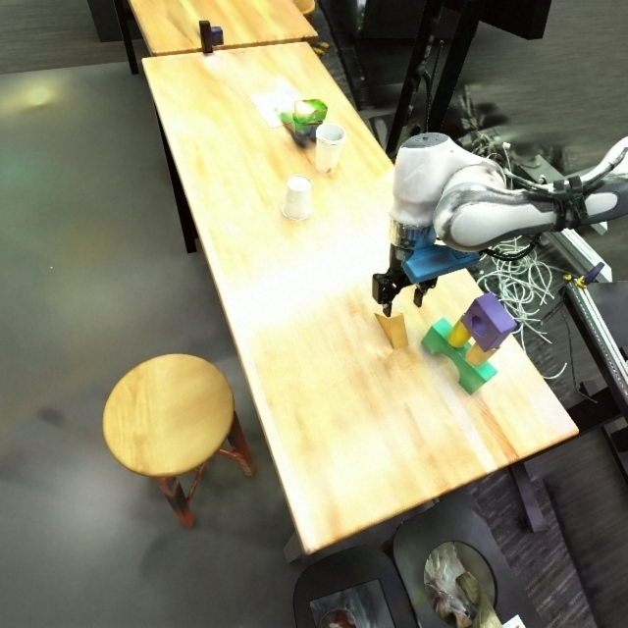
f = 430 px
I'd like to know which is nearer the camera: the white container at (327, 135) or the purple block at (481, 323).
purple block
I'd like to know which is nearer the camera: the triangle block at (389, 326) or the white rectangular sheet at (276, 106).
triangle block
I'd like to know which is nearer the camera: the spot at (120, 616) or the green arch block at (442, 327).
green arch block at (442, 327)
I'd like to know which is nearer the camera: the spot at (508, 501) or the spot at (296, 301).
spot at (296, 301)
I'd like to know which is nearer the camera: the spot at (525, 402) or the spot at (202, 583).
spot at (525, 402)
I'd like to know which is nearer the camera: the spot at (330, 178) or the spot at (343, 288).
spot at (343, 288)
What is the Euclidean distance between the white container at (327, 135) and the triangle block at (389, 326) (inches)? Digits only.
22.9
How far do you reckon the white rectangular sheet at (276, 106) is from the purple block at (481, 323) (inches)? Digits only.
38.1
